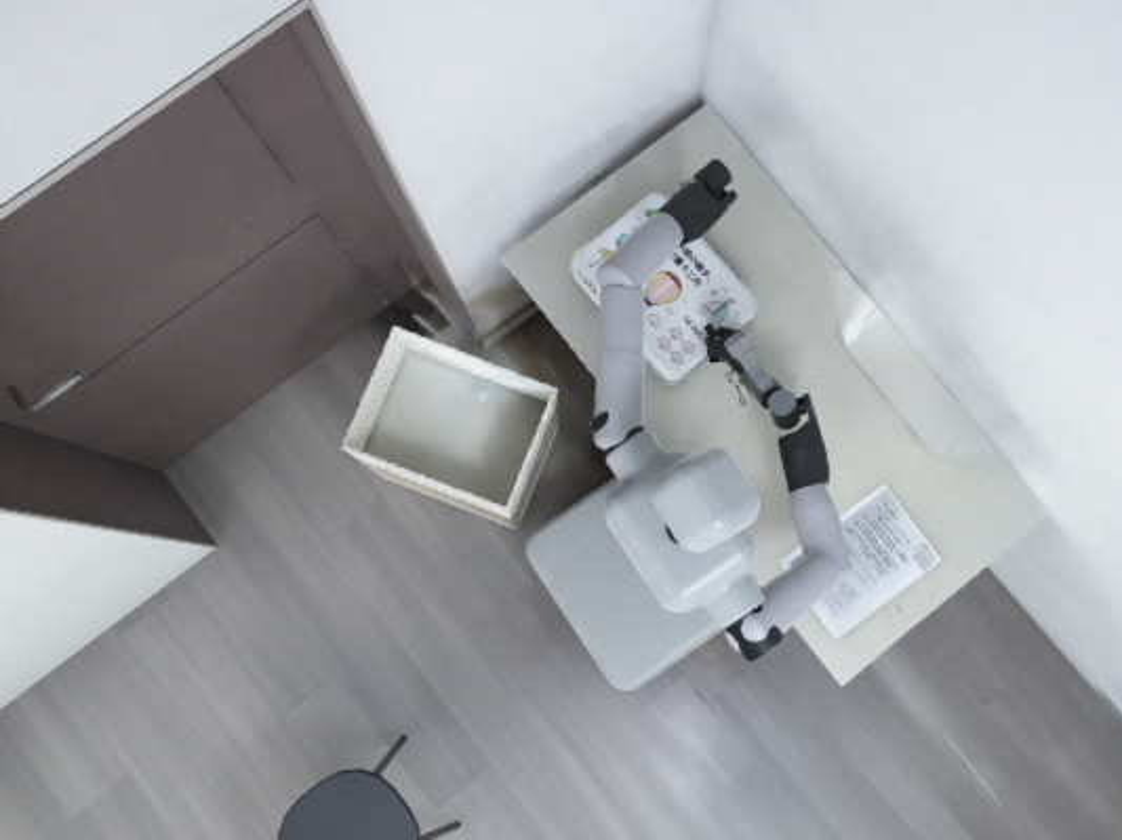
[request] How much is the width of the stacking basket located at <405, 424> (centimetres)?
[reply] 41 cm
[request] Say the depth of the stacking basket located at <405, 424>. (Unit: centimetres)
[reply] 307 cm
